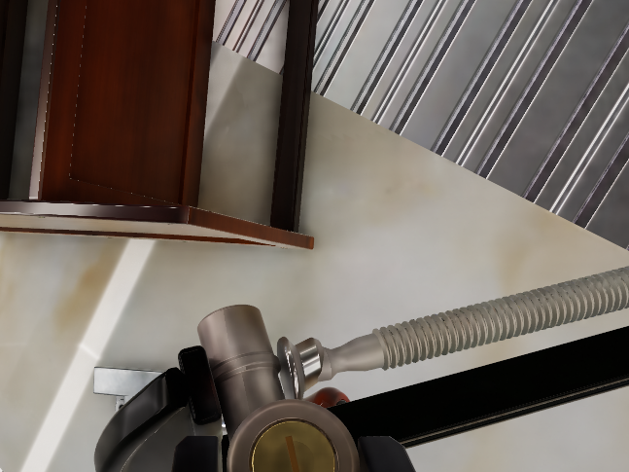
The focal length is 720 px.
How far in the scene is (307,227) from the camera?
62.3 cm

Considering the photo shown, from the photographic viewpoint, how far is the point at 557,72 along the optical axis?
0.555 meters

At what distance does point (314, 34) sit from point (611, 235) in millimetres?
291

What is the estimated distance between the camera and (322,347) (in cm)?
19.8

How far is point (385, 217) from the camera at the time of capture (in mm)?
596

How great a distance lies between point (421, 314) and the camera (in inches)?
22.72

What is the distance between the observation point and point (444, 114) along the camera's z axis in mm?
586

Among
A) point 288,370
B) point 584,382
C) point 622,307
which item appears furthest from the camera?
point 584,382

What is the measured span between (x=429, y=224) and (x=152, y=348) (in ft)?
0.948

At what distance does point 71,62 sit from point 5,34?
311mm

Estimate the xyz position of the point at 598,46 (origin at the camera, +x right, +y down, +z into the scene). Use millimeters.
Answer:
(205, -138, 546)

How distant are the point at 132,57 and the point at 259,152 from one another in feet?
0.458

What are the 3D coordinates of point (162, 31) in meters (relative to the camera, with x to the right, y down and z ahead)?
(-0.131, -0.177, 0.616)

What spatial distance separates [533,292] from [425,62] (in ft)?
1.351

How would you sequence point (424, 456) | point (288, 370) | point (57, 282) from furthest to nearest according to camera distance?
point (57, 282) > point (424, 456) > point (288, 370)

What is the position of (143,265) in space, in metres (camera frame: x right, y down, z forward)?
(-0.167, 0.029, 0.690)

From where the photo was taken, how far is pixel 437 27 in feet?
1.953

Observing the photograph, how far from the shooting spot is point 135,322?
0.687 m

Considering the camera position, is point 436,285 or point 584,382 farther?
point 436,285

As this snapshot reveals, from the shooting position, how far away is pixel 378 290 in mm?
593

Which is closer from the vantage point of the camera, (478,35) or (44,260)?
(478,35)

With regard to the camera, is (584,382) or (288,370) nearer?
(288,370)

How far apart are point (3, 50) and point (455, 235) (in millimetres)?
525
